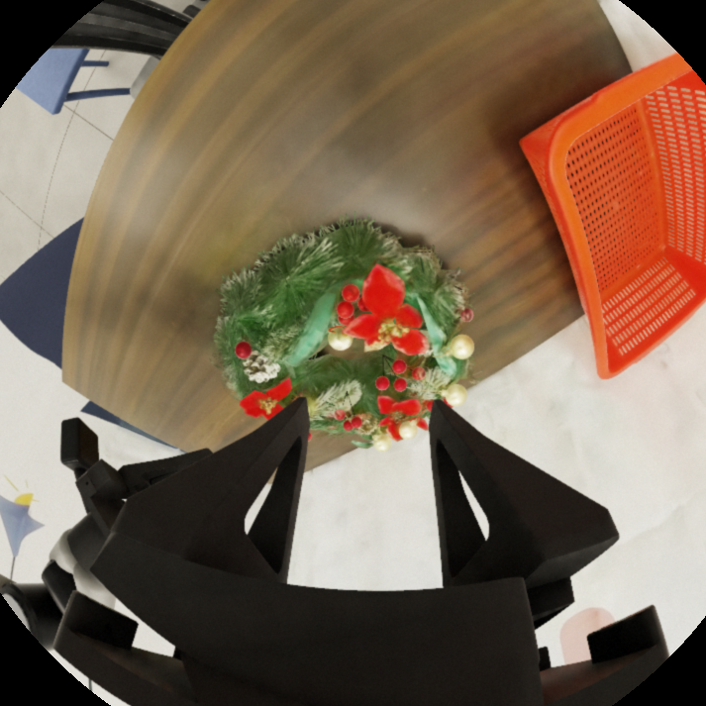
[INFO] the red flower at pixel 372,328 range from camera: 253 mm
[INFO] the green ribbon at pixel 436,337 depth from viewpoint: 279 mm
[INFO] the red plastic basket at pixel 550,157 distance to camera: 120 mm
